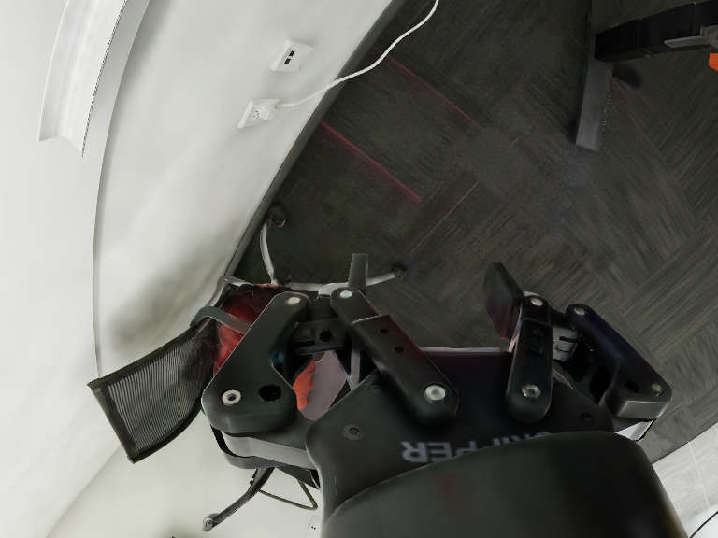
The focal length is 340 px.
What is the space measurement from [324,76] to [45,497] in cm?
177.9

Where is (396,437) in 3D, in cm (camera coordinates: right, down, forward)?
(0.9, 3.9, 7.2)

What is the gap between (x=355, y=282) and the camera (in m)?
0.138

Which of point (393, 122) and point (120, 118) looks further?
point (393, 122)

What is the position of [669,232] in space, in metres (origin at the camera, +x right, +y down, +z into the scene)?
(1.130, -0.134, 0.877)

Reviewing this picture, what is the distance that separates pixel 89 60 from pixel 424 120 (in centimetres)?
96.1

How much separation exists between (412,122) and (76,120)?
0.956 m

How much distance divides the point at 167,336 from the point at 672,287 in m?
2.029

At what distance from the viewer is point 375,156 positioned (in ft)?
3.619

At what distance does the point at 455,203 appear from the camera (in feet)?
3.607

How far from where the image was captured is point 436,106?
96.8 centimetres

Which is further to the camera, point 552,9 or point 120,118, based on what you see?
point 552,9

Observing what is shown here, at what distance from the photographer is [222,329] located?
91.5cm

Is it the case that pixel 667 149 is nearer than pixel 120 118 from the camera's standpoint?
No

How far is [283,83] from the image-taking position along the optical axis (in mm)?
682

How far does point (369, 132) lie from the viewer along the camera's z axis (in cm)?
106.8

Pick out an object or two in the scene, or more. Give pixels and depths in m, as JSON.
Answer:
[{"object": "whiteboard tray", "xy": [86, 50], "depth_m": 0.197}, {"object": "chair", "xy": [143, 400], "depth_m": 0.696}]

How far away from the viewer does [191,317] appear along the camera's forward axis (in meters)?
1.352
